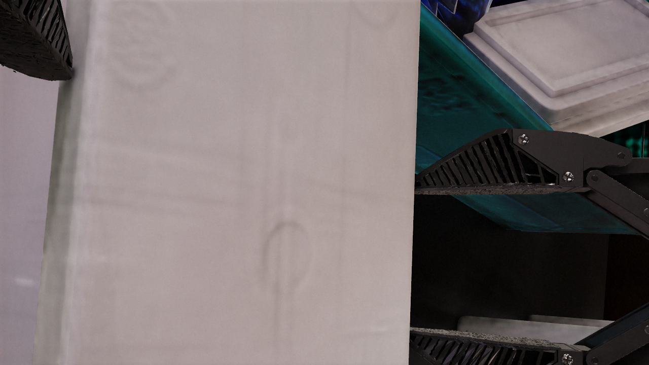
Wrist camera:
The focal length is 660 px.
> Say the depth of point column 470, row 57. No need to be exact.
44 cm
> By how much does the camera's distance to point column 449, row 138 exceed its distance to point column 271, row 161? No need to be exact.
35 cm
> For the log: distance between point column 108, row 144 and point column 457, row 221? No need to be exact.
62 cm
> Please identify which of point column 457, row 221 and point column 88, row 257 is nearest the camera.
point column 88, row 257
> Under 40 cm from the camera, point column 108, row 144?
yes
